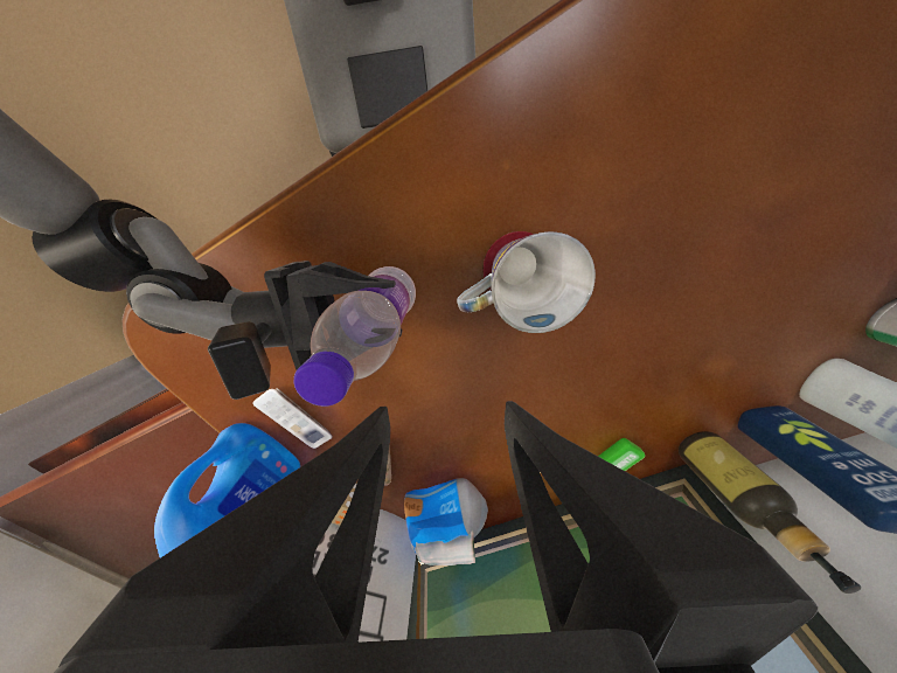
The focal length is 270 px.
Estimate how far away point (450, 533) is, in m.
0.46
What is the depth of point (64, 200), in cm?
19.2
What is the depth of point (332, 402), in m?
0.16
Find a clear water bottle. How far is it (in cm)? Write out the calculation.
Position in the image: (370, 321)
Edges: (336, 300), (398, 339)
Apparent span = √((398 − 336)² + (339 − 300)²) = 73 px
Real span ≈ 5.5 cm
Distance from the camera = focal length × real span ÷ apparent span = 270 × 5.5 ÷ 73 = 20.3 cm
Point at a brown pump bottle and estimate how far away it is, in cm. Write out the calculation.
Position in the image: (741, 483)
Edges: (725, 504), (757, 466)
Apparent span = √((757 − 725)² + (504 − 466)²) = 50 px
Real span ≈ 7.4 cm
Distance from the camera = focal length × real span ÷ apparent span = 270 × 7.4 ÷ 50 = 40.0 cm
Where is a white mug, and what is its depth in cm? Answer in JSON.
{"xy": [521, 284], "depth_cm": 34.5}
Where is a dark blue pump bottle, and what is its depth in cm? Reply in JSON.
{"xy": [832, 476], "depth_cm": 33.8}
